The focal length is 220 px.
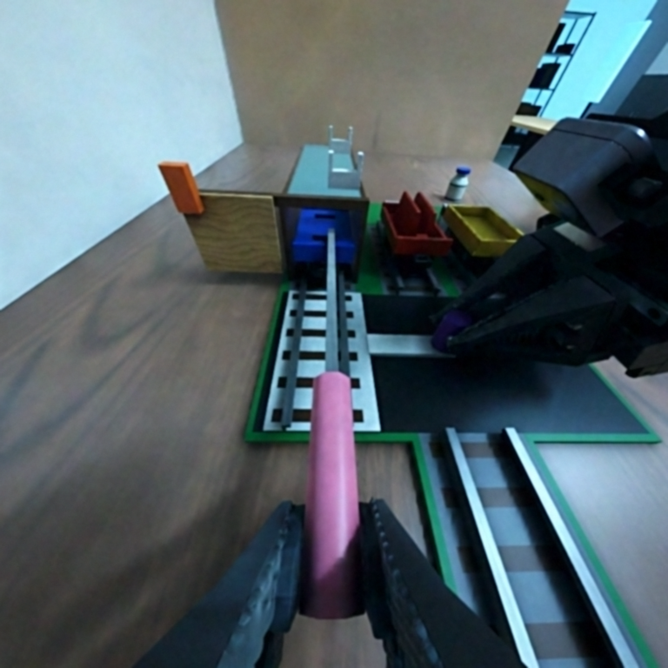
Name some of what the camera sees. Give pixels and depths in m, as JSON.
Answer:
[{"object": "red wagon", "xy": [403, 226], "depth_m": 0.244}, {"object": "container", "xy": [452, 193], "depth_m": 0.442}, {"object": "pink rod", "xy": [333, 505], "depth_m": 0.064}]

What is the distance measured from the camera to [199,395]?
0.16 meters

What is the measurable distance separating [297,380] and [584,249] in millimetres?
191

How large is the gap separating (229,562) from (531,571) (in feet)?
0.47

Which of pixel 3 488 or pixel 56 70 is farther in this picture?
pixel 56 70

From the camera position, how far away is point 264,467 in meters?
0.13

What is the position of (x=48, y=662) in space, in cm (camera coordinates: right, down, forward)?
(-11.1, 12.7, 8.7)

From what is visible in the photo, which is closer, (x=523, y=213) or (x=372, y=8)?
(x=523, y=213)

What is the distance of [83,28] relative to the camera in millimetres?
262

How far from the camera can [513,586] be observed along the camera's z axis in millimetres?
102

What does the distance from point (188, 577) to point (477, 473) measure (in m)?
0.16

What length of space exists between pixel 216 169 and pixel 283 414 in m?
0.63

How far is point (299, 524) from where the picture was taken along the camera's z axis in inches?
2.59

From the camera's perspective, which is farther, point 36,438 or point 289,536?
point 36,438

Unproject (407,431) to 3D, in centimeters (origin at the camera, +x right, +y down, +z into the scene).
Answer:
(4.8, 6.3, 14.5)

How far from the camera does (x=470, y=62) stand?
1.921 feet

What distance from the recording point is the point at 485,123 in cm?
67.6

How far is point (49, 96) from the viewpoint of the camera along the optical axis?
233 millimetres
